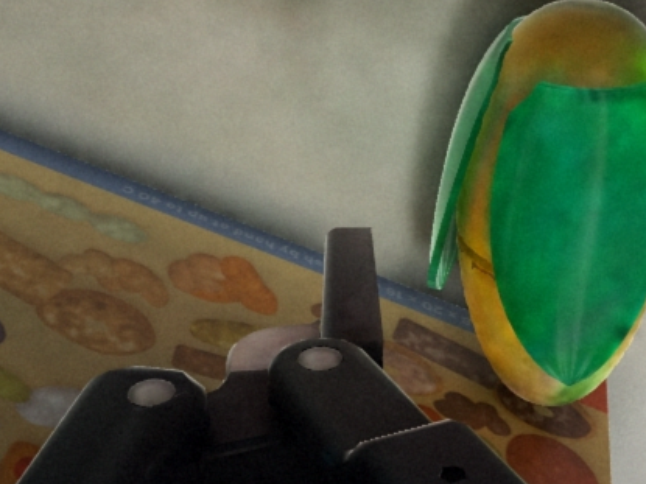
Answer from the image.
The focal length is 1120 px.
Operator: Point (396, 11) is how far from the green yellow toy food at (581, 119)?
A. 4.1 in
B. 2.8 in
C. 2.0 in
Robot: C. 2.0 in
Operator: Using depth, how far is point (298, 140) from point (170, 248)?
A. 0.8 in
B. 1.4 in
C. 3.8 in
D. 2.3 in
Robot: B. 1.4 in
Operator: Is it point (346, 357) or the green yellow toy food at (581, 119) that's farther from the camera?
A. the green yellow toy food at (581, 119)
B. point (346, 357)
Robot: A. the green yellow toy food at (581, 119)
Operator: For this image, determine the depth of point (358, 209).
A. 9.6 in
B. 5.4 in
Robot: A. 9.6 in
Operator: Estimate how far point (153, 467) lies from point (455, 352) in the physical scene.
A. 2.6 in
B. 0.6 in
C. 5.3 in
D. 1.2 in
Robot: C. 5.3 in
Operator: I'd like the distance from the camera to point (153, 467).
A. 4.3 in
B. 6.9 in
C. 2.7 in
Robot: A. 4.3 in
